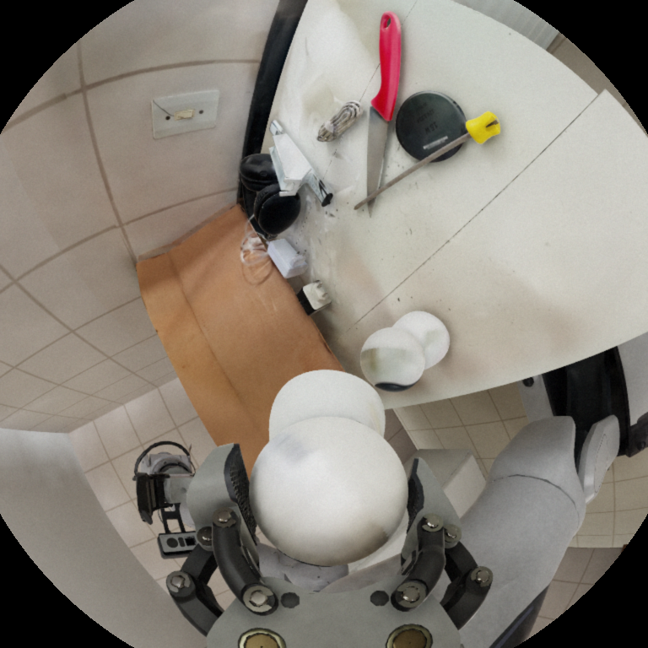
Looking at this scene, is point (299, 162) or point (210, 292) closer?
point (299, 162)

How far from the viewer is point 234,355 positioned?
53.3 centimetres

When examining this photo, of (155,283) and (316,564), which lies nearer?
(316,564)

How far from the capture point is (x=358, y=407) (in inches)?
5.42

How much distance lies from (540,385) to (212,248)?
1.117 m

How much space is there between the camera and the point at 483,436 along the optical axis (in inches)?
55.32

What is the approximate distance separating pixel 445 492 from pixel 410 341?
160.4 centimetres

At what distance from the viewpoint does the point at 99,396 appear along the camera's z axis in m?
1.089

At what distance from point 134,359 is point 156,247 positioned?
765mm

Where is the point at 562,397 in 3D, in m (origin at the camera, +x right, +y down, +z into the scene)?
(0.910, 0.282, 0.661)

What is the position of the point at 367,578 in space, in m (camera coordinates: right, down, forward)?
(0.055, 0.321, 0.211)

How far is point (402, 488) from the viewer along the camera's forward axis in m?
0.092

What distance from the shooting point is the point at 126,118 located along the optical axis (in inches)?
9.56

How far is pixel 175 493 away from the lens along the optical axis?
10.16 inches

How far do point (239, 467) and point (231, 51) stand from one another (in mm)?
550

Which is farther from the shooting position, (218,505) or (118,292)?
(118,292)

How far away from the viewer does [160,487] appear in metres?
0.245
